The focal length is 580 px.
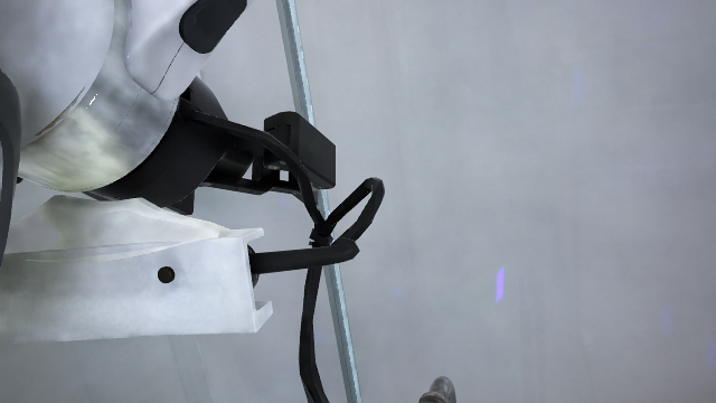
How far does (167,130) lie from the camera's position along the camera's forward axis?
0.809 ft

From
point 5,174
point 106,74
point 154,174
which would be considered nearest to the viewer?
point 5,174

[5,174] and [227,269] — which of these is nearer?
[5,174]

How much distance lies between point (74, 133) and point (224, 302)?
7.9cm

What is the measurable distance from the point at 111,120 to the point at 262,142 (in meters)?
0.07

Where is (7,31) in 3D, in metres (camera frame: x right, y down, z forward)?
(-0.098, -0.047, 0.163)

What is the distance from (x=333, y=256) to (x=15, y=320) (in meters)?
0.14

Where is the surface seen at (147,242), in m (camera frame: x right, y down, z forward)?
(-0.080, 0.015, 0.222)

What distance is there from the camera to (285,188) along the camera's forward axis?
34.5 cm

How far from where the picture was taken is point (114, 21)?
0.657 feet

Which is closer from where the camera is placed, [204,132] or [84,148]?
[84,148]

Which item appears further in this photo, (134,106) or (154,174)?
(154,174)

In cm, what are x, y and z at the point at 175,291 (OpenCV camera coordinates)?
(-6.9, 3.4, 22.1)

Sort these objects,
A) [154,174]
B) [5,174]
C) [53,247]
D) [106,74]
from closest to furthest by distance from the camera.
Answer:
[5,174] < [106,74] < [53,247] < [154,174]

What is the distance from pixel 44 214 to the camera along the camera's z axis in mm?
240

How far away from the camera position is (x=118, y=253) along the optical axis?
0.22 meters

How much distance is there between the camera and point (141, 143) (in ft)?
0.75

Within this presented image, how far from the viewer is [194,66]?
235 mm

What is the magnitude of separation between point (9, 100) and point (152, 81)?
65 millimetres

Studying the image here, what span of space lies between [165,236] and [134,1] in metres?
0.09

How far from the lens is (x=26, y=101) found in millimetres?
179

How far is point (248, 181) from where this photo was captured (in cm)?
33.0
